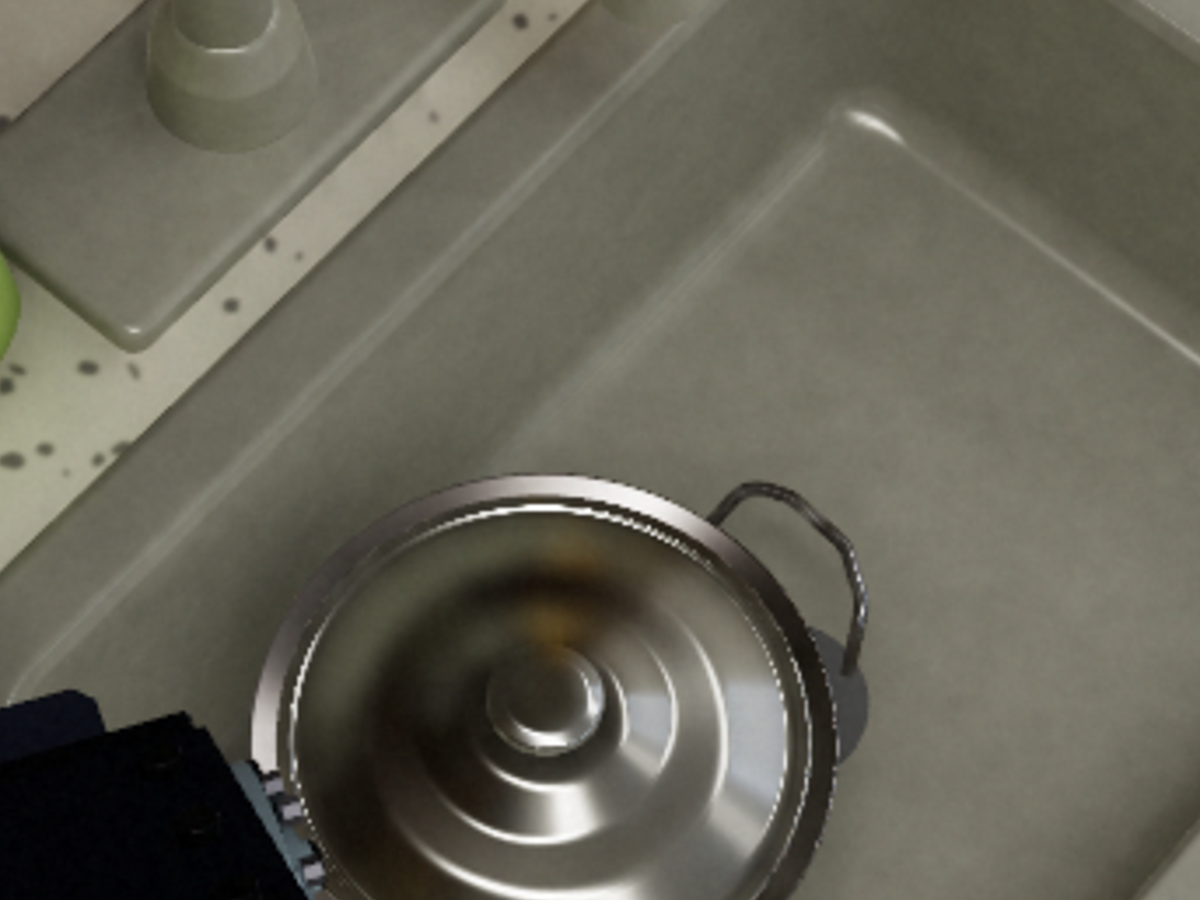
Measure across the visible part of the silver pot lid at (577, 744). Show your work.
Actual span ≈ 8.9 cm
Edge pixels: (276, 744), (811, 744)
Span in pixels = 811 - 276 = 535 px
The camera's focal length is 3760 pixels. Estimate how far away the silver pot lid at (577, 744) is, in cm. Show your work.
Depth = focal length × actual span / span in pixels = 3760 × 8.9 / 535 = 62.5 cm
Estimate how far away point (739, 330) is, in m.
0.712
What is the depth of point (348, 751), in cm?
61.8
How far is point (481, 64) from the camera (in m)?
0.659
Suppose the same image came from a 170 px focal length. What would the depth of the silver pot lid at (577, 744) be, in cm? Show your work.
Depth = focal length × actual span / span in pixels = 170 × 8.9 / 535 = 2.8 cm
